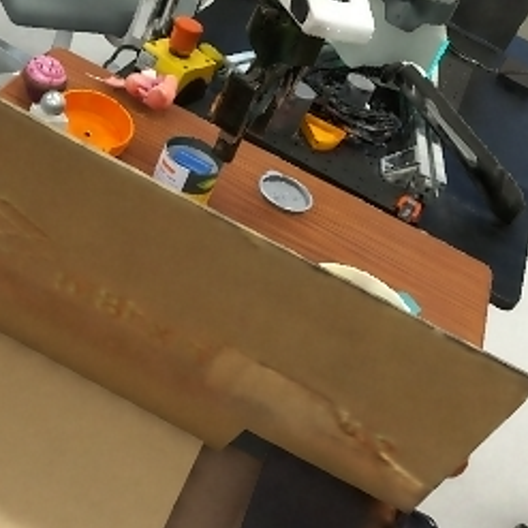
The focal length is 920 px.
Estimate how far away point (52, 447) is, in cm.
84.4
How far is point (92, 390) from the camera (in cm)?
91.2
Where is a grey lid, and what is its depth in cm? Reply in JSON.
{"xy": [285, 187], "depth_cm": 108.0}
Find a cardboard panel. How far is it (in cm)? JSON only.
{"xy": [159, 358], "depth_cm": 85.4}
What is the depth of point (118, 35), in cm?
191.2
